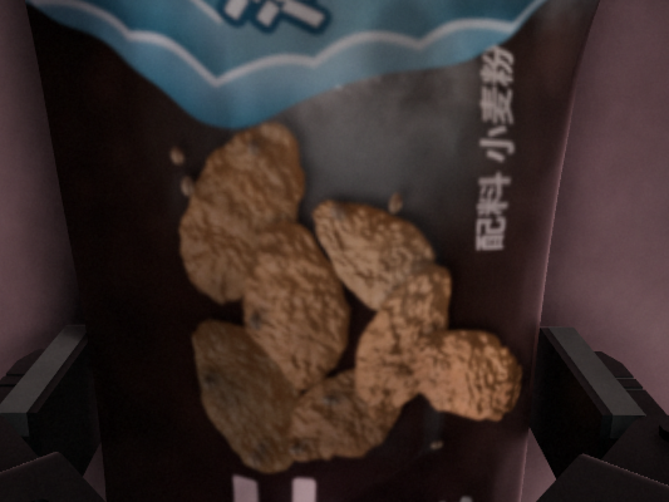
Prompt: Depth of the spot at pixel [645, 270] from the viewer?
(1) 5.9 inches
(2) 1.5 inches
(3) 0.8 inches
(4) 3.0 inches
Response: 1

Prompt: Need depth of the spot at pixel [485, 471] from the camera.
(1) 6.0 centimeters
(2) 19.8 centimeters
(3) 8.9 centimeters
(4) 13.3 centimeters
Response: 4

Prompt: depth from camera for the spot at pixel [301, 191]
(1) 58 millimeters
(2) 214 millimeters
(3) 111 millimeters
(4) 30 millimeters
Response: 3

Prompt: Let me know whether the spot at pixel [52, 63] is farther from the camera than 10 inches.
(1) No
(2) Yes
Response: 1

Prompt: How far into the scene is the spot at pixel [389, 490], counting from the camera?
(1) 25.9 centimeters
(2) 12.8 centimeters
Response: 2

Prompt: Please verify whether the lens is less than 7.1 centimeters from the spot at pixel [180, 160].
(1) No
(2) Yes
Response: 1

